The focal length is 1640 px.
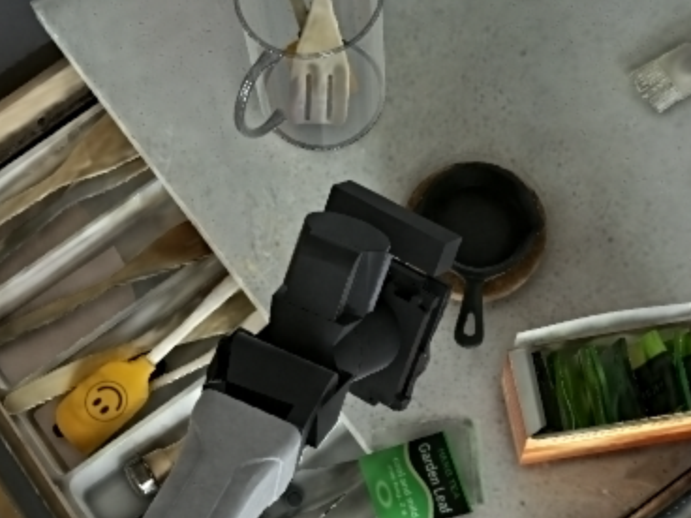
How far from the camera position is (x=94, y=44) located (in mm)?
1446

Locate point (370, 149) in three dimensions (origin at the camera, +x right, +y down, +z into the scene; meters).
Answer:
(0.021, -0.093, 1.405)

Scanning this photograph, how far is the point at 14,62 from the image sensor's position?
1533mm

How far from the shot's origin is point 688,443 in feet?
4.33

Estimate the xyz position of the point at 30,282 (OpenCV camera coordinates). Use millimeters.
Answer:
(-294, 23, 1526)

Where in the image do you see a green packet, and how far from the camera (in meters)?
(423, 490), 1.310 meters

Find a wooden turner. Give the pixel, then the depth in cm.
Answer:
(102, 158), 153.6 cm

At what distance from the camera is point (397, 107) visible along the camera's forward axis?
141.6cm

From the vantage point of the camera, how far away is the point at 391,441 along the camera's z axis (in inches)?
52.28

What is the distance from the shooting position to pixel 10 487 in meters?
1.38

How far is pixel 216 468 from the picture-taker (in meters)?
0.95

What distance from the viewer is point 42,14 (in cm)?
145.8
